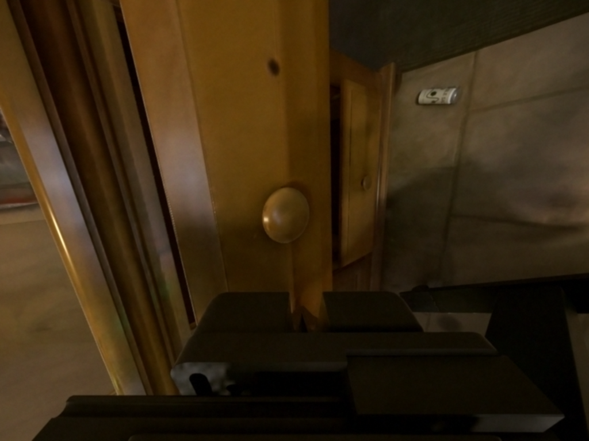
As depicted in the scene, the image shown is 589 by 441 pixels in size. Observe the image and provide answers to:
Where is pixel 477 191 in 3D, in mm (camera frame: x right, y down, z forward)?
(550, -88, 538)

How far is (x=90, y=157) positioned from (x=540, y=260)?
95.4 cm

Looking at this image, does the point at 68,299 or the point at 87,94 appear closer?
the point at 87,94

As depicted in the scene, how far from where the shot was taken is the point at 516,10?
422 millimetres

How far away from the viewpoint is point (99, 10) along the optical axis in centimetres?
22.9

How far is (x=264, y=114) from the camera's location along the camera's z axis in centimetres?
13.7

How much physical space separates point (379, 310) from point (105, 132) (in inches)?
14.27

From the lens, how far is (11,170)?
1.052ft

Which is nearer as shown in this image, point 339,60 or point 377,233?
point 339,60

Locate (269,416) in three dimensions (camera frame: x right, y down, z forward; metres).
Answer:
(-0.004, 0.033, 0.030)

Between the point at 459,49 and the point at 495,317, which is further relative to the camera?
the point at 459,49

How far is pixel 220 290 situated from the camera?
5.54 inches

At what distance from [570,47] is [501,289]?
554 mm

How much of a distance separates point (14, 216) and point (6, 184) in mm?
162

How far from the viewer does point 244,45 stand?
0.121 meters

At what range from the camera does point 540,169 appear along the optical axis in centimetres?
44.3

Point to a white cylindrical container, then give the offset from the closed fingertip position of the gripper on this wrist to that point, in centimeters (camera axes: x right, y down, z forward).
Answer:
(435,96), offset (42.5, -45.1, 39.6)

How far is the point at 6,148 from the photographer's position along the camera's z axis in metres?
0.317
